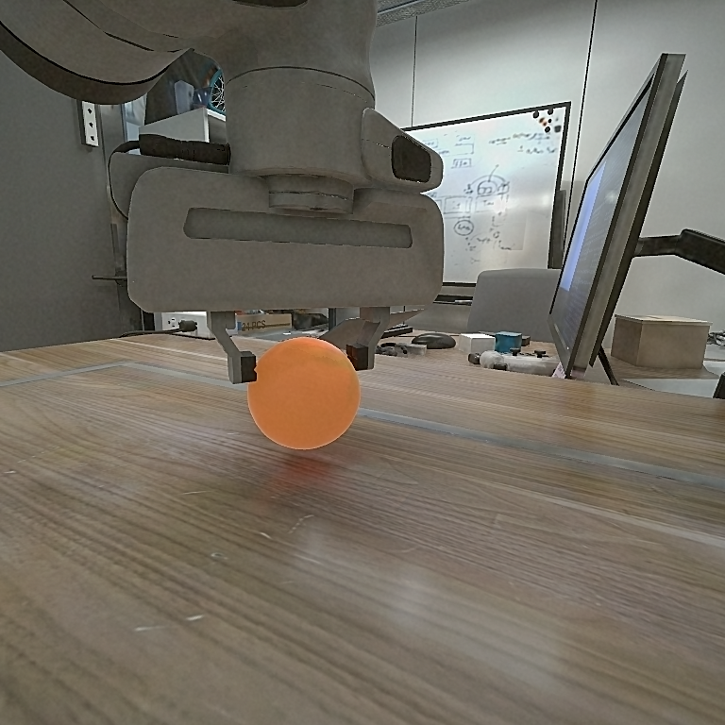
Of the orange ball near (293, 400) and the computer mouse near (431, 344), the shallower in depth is the orange ball.
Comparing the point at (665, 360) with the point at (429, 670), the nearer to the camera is the point at (429, 670).
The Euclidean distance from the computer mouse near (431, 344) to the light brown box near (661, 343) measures 0.49 metres.
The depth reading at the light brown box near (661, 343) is 0.88 metres.
